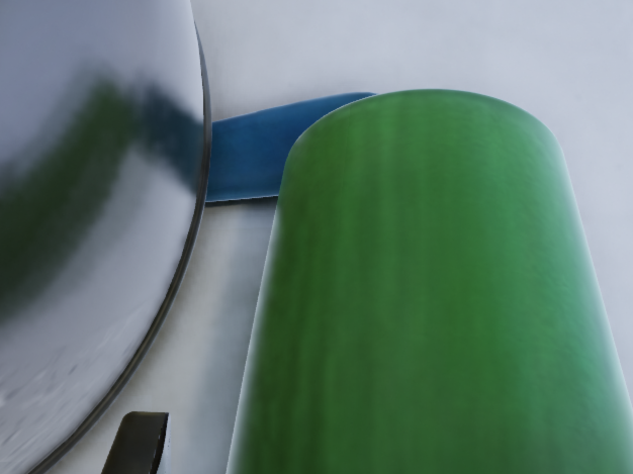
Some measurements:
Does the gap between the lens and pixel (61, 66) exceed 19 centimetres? no
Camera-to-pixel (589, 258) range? 18.4 centimetres
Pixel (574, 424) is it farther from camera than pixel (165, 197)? no
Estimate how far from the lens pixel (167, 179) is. 18.9 centimetres
